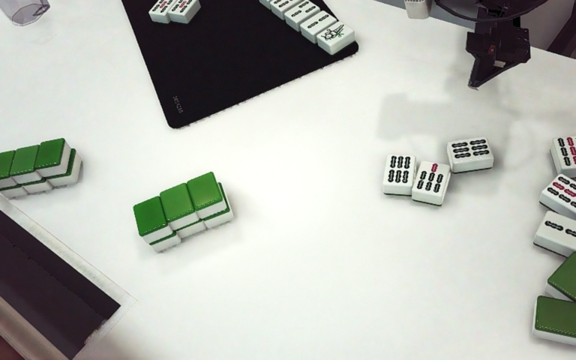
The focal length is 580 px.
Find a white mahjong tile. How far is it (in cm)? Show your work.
Position in the image: (325, 41)
Opposite edges: (320, 48), (351, 28)
Apparent size = √((351 − 320)² + (48 − 28)²) = 37 px
True size ≈ 5.1 cm
Depth = focal length × true size ÷ apparent size = 580 × 5.1 ÷ 37 = 79.9 cm
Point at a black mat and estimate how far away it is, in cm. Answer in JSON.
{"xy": [245, 65], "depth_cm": 83.0}
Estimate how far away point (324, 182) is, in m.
0.685
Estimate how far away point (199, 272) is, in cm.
64.3
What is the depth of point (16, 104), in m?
0.883
